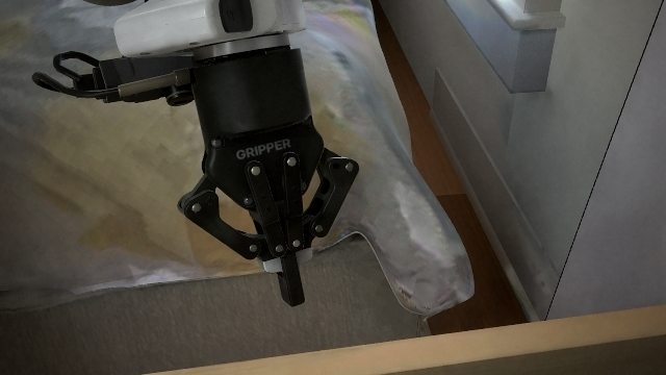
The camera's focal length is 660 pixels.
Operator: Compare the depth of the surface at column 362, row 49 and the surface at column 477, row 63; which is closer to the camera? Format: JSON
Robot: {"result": "surface at column 362, row 49"}
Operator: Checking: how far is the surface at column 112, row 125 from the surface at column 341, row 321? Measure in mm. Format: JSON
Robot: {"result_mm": 464}
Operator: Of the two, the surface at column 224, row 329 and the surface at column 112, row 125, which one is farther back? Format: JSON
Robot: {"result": "surface at column 224, row 329"}
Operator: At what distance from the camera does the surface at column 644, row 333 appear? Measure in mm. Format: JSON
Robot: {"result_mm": 514}
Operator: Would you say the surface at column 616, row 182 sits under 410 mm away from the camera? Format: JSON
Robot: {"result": false}
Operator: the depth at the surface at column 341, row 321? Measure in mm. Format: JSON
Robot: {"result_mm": 1068}
